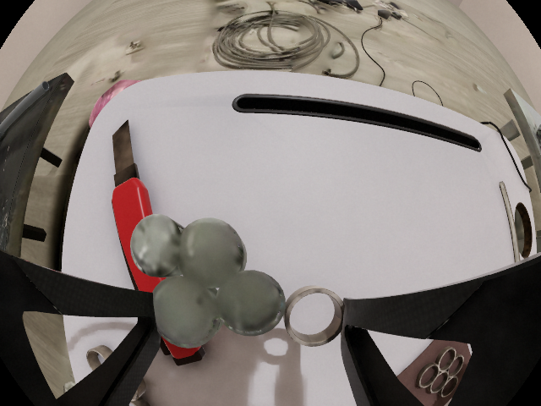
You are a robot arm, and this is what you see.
[INFO] finger alignment to the saw blade located at (x=506, y=205): 30 cm to the right, 4 cm up
[INFO] TCP to the saw blade located at (x=506, y=205) along tool axis: 7 cm
